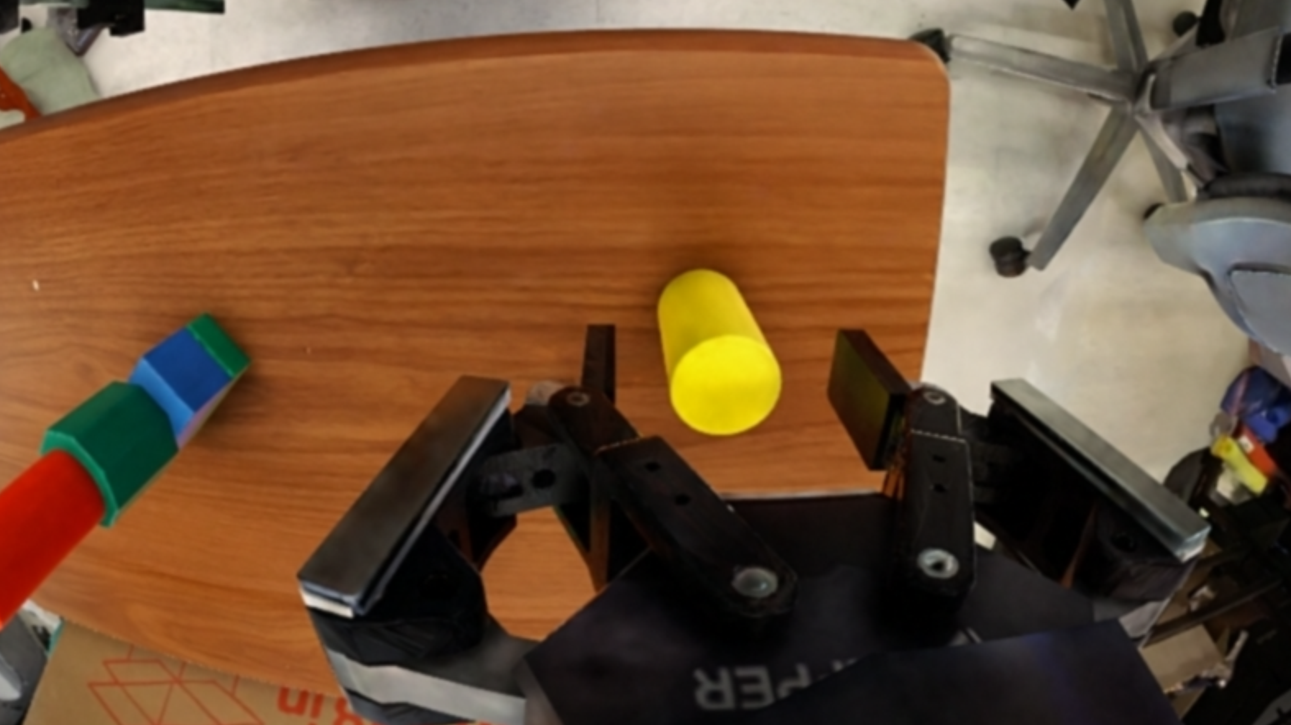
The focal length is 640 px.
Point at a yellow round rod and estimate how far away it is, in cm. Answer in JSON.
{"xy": [711, 341], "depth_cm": 16.1}
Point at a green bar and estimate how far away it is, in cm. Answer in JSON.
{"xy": [225, 350], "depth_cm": 21.8}
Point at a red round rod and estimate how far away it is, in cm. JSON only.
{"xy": [10, 528], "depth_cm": 11.1}
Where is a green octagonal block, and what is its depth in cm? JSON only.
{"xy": [105, 435], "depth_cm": 15.7}
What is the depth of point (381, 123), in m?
0.20
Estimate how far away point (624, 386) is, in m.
0.23
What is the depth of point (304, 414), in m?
0.24
